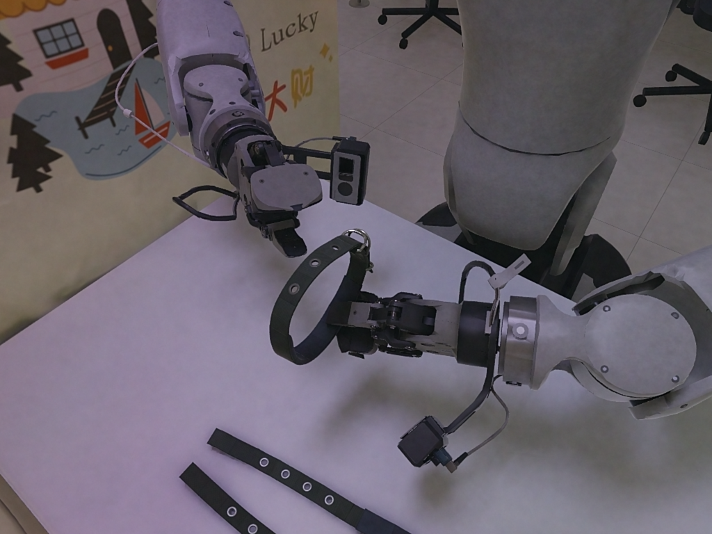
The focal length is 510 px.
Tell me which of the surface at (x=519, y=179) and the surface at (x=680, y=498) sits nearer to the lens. Pretty sure it's the surface at (x=680, y=498).
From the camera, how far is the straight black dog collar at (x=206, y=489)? Approximately 51 cm.
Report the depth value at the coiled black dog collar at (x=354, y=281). Around 48 cm.
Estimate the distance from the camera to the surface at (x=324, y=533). Estimated at 50 cm.
